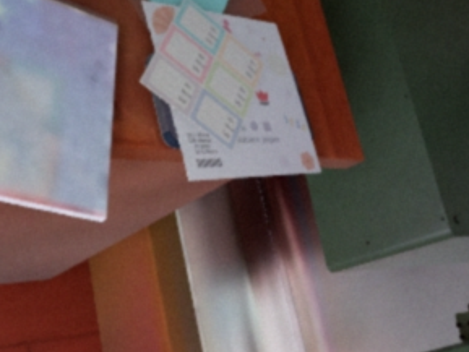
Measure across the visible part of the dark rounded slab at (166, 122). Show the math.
Real span: about 3.8 cm
Edges: (160, 97), (172, 147)
Apparent span = sqrt((172 - 160)^2 + (147 - 97)^2) = 51 px
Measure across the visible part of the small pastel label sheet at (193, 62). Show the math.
Real span: about 8.9 cm
Edges: (162, 38), (249, 105)
Apparent span = sqrt((249 - 162)^2 + (105 - 38)^2) = 110 px
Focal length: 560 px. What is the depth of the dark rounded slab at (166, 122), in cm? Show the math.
Depth = focal length * real span / apparent span = 560 * 3.8 / 51 = 41.7 cm
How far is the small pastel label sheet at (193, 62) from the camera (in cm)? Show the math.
Depth = focal length * real span / apparent span = 560 * 8.9 / 110 = 45.3 cm
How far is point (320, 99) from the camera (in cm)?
55.4
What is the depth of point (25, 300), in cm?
105.6
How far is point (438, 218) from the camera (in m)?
0.641
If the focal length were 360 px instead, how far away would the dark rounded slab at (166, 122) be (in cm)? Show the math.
Depth = focal length * real span / apparent span = 360 * 3.8 / 51 = 26.8 cm
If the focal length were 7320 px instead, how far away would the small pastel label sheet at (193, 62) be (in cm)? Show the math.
Depth = focal length * real span / apparent span = 7320 * 8.9 / 110 = 592.3 cm
